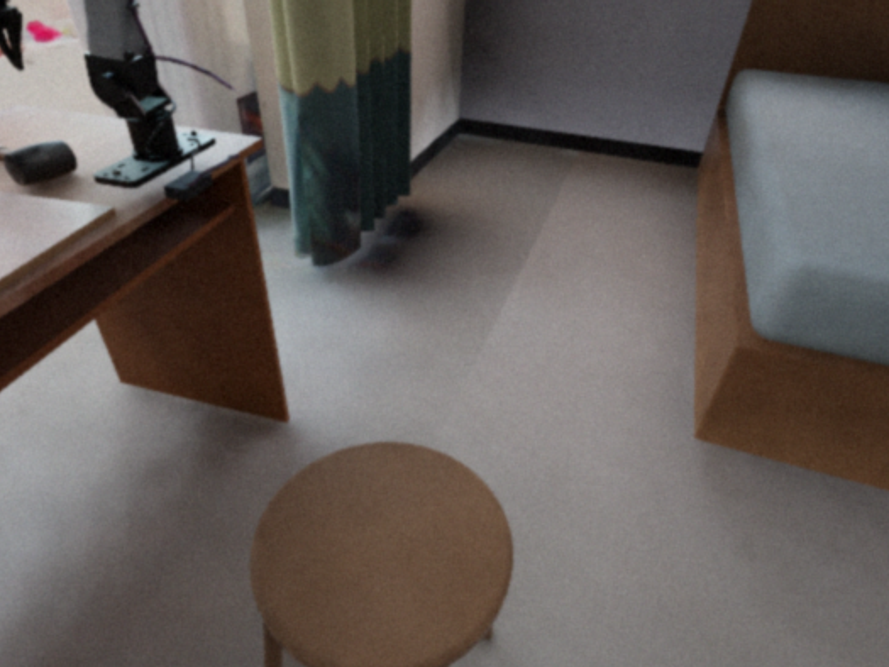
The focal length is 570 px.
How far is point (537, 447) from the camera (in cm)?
141.0
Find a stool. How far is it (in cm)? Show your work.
Location: (386, 527)
Opposite edges: (250, 559), (513, 559)
Span in pixels = 513 − 250 = 263 px
Physical span ≈ 31.1 cm
Distance from the camera = focal length × physical span ÷ span in pixels = 570 × 31.1 ÷ 263 = 67.4 cm
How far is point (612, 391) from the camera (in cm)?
157.7
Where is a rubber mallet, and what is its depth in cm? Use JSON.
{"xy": [43, 158], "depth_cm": 83.1}
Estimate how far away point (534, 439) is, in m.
1.432
